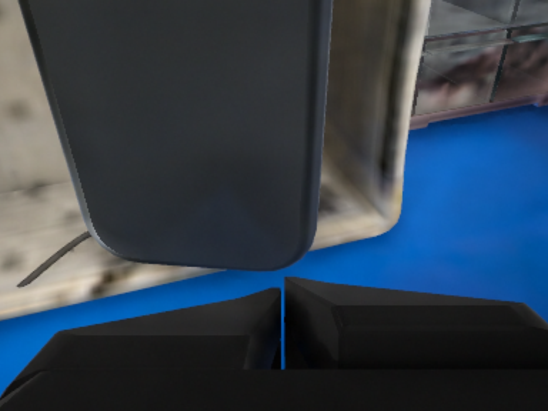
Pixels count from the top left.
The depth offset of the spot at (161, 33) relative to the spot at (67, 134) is -0.027m.
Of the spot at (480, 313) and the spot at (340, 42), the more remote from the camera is the spot at (340, 42).
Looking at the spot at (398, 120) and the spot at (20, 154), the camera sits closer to the spot at (398, 120).
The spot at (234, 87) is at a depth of 0.157m.
